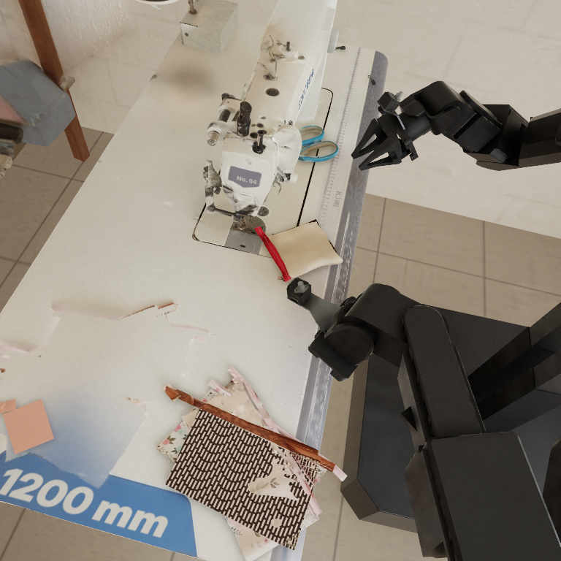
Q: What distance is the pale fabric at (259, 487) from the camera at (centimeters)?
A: 63.2 cm.
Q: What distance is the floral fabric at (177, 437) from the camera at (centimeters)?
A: 66.3 cm.
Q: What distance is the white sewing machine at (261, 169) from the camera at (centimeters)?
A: 68.1 cm.
